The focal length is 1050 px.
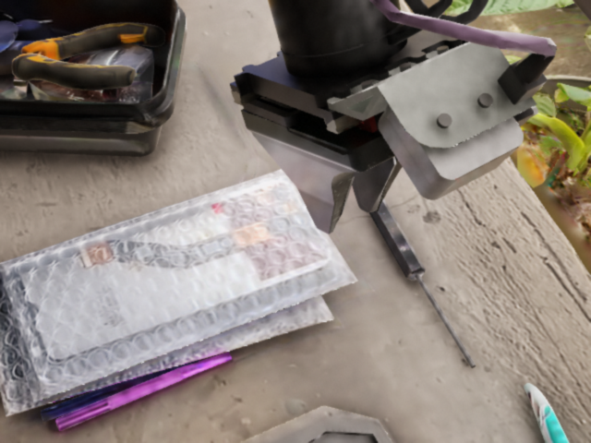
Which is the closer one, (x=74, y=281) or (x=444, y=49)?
(x=444, y=49)

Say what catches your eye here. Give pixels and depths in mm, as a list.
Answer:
- dark screwdriver (410, 257): 594 mm
- bubble wrapped packet (194, 247): 572 mm
- purple rod (66, 423): 528 mm

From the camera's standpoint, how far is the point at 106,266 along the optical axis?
563 millimetres

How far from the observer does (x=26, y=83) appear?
0.66 meters

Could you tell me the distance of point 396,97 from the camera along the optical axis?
15.60 inches

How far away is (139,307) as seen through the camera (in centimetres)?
54.7

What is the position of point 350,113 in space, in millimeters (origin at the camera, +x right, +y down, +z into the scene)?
(22, -44, 426)

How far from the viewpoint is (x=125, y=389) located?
21.32 inches

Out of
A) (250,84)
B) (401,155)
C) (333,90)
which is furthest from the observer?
(250,84)

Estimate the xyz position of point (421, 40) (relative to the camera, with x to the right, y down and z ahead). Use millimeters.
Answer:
(57, -82, 471)

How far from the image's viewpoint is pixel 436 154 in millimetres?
395

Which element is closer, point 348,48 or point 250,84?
point 348,48

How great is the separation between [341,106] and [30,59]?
0.948 ft

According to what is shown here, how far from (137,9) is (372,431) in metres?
0.32

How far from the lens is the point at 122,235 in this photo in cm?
57.7

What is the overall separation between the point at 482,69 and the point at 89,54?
342 mm

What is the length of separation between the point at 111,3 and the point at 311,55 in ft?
0.86

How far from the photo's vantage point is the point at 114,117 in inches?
23.91
